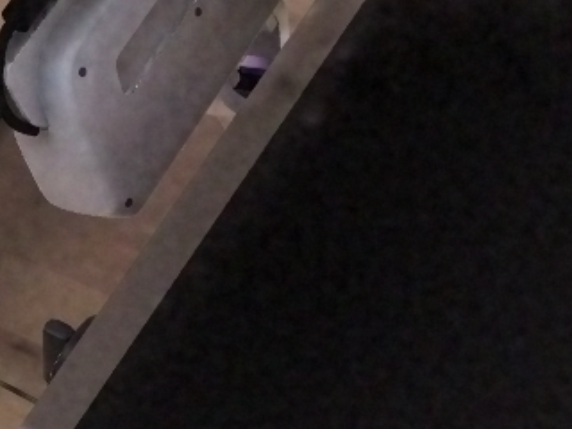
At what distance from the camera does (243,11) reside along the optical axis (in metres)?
0.895

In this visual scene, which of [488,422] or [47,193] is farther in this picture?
[47,193]

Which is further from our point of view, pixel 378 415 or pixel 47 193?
pixel 47 193

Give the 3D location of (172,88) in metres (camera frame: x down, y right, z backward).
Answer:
(-0.045, -0.040, -0.865)

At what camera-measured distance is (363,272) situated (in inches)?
30.84

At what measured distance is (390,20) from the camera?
84.1 cm

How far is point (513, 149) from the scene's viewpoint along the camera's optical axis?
31.90 inches

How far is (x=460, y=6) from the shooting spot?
845 mm

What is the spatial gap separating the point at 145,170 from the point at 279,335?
11.4 cm

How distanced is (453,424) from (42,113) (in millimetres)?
184

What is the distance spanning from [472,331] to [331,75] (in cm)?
11.1

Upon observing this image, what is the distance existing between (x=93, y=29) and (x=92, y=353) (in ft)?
0.400

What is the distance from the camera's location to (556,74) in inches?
32.58

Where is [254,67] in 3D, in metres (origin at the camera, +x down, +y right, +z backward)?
(-0.057, -0.012, -0.938)

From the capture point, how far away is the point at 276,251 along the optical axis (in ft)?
2.586

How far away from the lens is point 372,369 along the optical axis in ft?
2.503

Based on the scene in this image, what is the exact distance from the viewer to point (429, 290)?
2.557 feet

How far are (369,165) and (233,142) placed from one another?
4.6 cm

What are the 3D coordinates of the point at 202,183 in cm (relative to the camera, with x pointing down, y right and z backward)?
(-1.0, -2.7, -80.3)

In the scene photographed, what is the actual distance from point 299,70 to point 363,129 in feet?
0.107

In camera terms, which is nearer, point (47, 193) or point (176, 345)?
point (176, 345)
